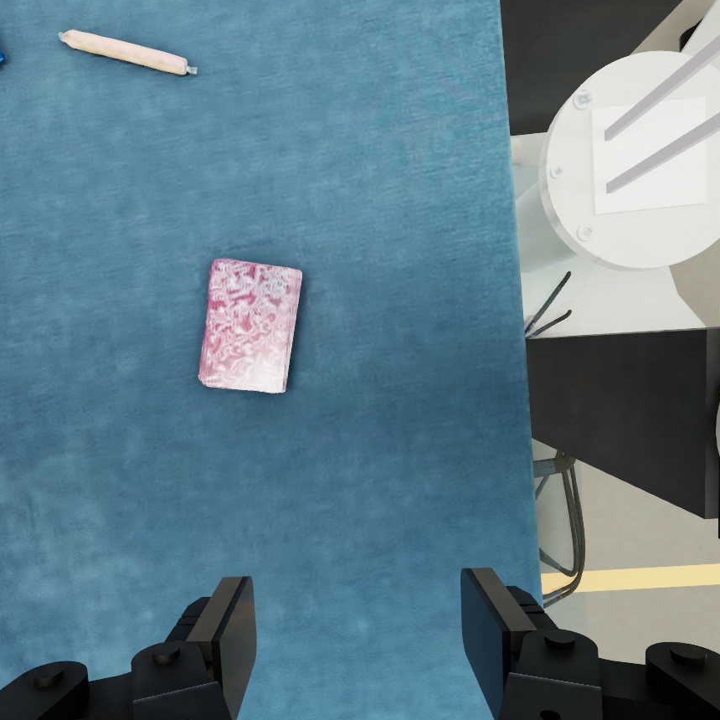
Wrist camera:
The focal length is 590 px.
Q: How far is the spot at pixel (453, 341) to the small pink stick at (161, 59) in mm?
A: around 278 millimeters
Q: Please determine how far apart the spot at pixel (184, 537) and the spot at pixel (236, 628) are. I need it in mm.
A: around 340 millimeters
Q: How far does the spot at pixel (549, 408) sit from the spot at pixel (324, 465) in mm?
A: around 434 millimeters
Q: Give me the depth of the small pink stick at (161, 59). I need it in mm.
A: around 418 millimeters
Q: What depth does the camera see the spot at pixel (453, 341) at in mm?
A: around 438 millimeters
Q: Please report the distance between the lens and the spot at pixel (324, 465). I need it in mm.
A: around 436 millimeters
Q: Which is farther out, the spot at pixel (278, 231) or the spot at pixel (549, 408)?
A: the spot at pixel (549, 408)
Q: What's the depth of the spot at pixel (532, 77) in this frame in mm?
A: around 889 millimeters
